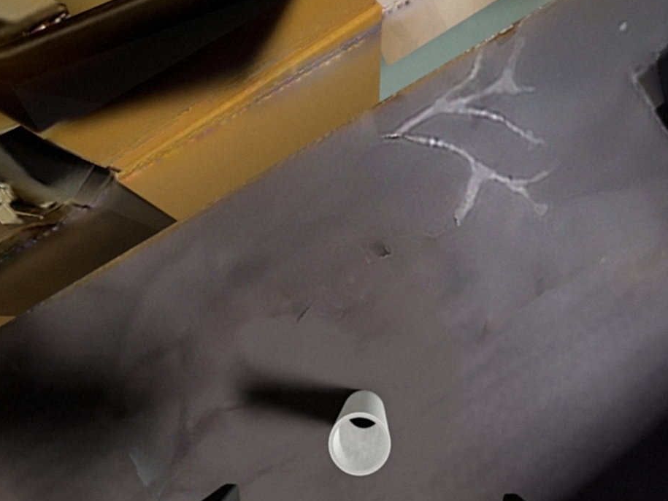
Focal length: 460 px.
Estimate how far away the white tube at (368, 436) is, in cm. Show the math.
Physical span ≈ 2.7 cm
Endpoints: (336, 421), (389, 447)
Span in the image = √((389 - 336)² + (447 - 421)²) = 59 px
Depth = focal length · physical span / span in the image = 460 · 2.7 / 59 = 21.1 cm
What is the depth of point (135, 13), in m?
0.329
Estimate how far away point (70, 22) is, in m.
0.307
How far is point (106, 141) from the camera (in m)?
0.590
